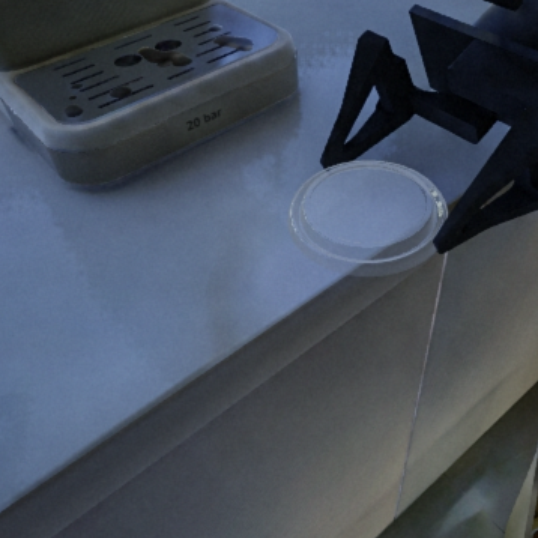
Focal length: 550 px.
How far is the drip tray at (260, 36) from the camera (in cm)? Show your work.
Actual size ~ 16.9 cm
Edges: (39, 105), (263, 24)
Size in pixels = sqrt((263 - 39)**2 + (105 - 24)**2) = 238 px
Distance = focal length * actual size / size in pixels = 550 * 16.9 / 238 = 39.1 cm
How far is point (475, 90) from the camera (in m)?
0.28
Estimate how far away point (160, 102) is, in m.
0.35
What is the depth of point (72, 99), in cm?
34.9
